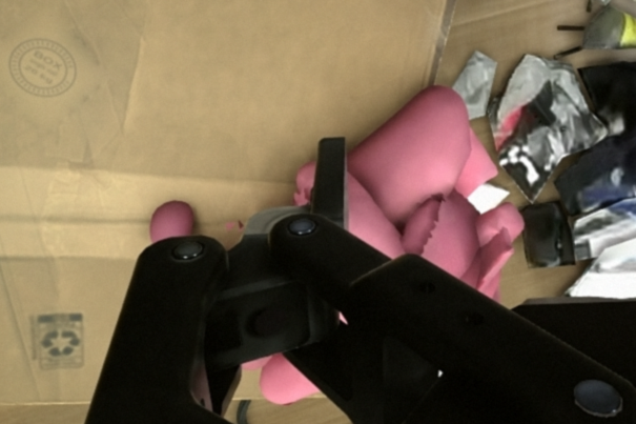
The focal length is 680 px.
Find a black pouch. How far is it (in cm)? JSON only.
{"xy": [547, 237], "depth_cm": 85.2}
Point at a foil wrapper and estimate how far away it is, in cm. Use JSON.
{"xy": [544, 100], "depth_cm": 77.9}
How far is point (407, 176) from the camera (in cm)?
42.6
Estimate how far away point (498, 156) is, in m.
0.804
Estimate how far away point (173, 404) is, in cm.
8.1
